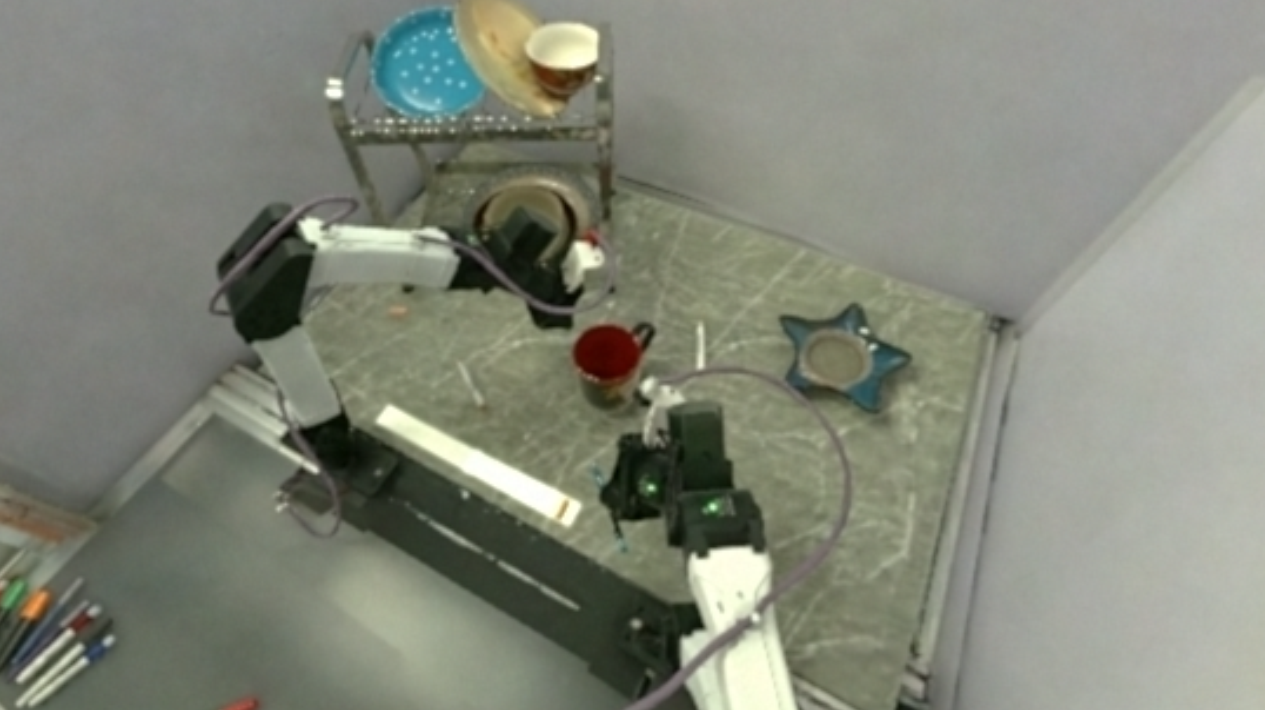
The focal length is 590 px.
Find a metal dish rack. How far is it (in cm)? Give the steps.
Pixel: (344, 132)
Opposite edges: (341, 141), (613, 136)
Apparent size = √((613 − 341)² + (141 − 136)²) = 272 px
Physical size ≈ 39.3 cm
Distance = focal length × physical size / apparent size = 590 × 39.3 / 272 = 85.2 cm
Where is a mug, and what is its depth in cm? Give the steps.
Pixel: (614, 353)
Opposite edges: (592, 406), (619, 324)
Apparent size = √((619 − 592)² + (406 − 324)²) = 86 px
Physical size ≈ 13.7 cm
Distance = focal length × physical size / apparent size = 590 × 13.7 / 86 = 94.0 cm
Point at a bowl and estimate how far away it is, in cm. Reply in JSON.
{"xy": [558, 55], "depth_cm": 92.6}
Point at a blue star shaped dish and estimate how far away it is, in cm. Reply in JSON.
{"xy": [821, 344], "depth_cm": 102.2}
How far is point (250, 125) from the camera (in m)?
0.926
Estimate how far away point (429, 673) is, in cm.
77.9
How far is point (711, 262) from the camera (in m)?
1.149
